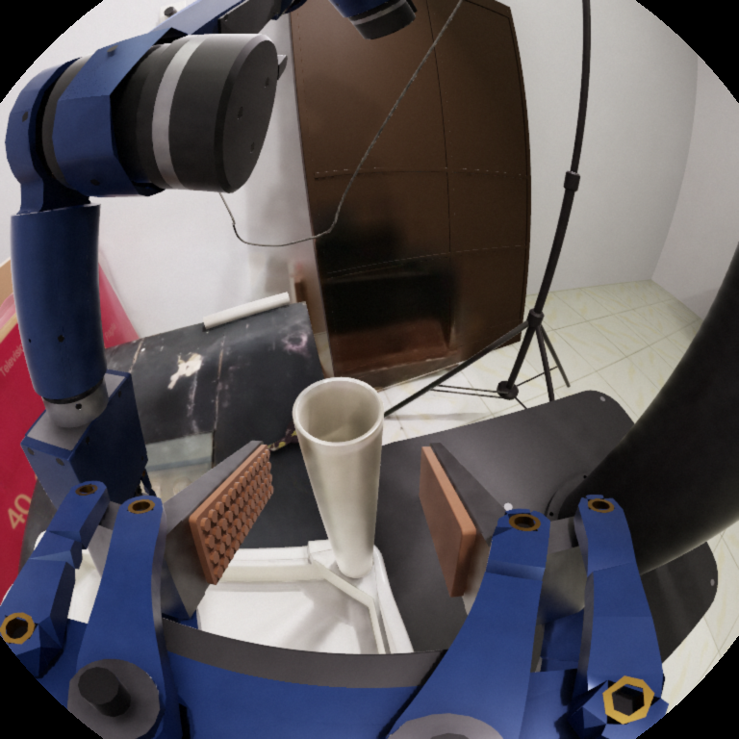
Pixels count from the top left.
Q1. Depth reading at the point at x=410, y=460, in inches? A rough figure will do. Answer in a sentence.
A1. I'd say 17 inches.

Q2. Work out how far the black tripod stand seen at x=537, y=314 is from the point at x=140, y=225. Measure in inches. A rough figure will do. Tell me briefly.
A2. 47 inches or so.

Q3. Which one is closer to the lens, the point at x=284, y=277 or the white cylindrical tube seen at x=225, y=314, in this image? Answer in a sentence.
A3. The nearer one is the white cylindrical tube seen at x=225, y=314.

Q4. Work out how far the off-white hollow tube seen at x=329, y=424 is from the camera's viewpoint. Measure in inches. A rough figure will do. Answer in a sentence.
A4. That's 4 inches.

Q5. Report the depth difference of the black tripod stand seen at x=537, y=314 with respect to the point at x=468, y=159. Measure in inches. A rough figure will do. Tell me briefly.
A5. Something like -4 inches.

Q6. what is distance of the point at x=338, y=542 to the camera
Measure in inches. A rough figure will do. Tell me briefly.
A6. Maybe 5 inches.

